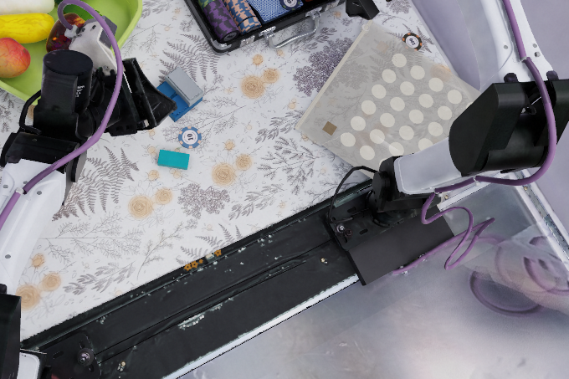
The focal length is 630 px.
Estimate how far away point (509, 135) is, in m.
0.656
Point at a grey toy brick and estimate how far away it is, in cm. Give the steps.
Position in the image: (188, 89)
Endpoints: (171, 72), (197, 100)
Span in pixels = √((197 − 171)² + (100 − 72)²) = 38 px
Physical span ≈ 6.6 cm
Distance = focal length × physical span ÷ span in pixels = 630 × 6.6 ÷ 38 = 109.4 cm
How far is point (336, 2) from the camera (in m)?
1.175
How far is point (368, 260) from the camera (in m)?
1.023
